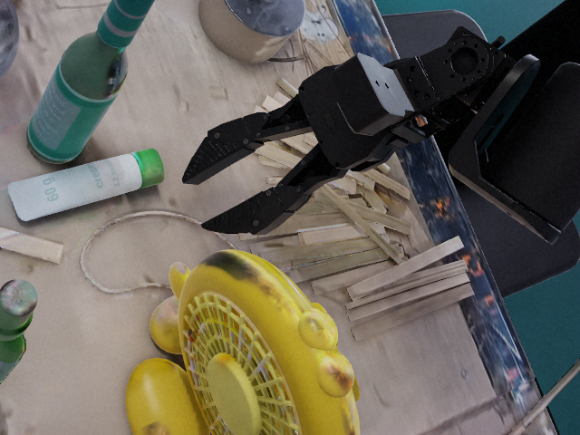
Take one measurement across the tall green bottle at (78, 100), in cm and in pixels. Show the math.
Physical span ~ 4.9 cm
Endpoints: (48, 82), (104, 115)
Apparent span = sqrt((104 - 48)**2 + (115 - 82)**2) = 65 px
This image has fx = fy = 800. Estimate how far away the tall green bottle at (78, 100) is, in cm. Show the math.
Depth = focal length * physical span / apparent span = 800 * 4.9 / 65 = 60.3 cm
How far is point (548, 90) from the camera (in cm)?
59.0
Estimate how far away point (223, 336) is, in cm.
57.2
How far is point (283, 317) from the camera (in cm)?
51.5
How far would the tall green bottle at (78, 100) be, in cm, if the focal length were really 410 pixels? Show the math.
Depth = focal length * physical span / apparent span = 410 * 4.9 / 65 = 30.9 cm
